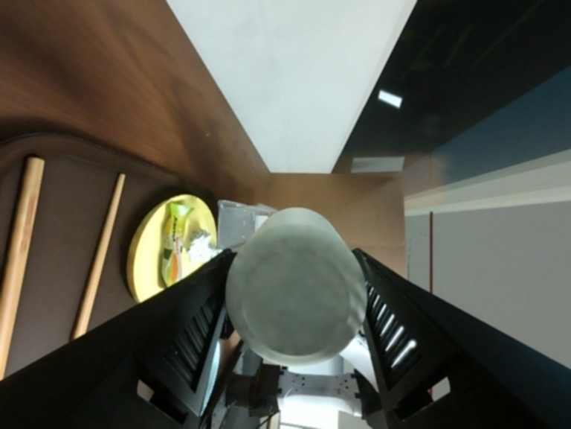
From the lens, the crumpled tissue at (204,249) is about 32.8 cm away.
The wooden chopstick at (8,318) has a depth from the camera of 12.2 cm.
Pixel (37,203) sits 13.9 cm from the camera.
